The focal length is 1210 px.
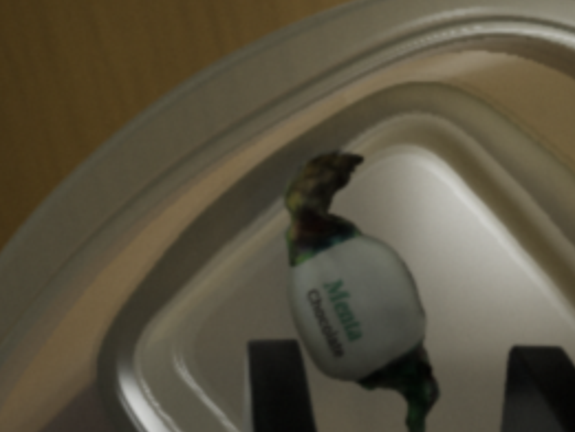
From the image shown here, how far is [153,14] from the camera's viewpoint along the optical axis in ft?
0.65

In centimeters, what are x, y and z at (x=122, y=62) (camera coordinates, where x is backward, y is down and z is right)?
(-20.0, -2.5, -2.7)

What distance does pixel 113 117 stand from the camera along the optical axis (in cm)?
20.2

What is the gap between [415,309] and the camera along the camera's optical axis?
19.5 cm

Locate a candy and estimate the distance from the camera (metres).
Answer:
(357, 329), 0.192 metres

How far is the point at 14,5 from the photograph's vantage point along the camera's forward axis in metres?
0.20

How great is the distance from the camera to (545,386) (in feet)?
0.51

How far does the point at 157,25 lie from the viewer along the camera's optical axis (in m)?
0.20

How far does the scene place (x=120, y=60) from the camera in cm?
20.0

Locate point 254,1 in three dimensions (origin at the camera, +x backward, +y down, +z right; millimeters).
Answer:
(-199, -35, -5)

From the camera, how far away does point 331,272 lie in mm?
191
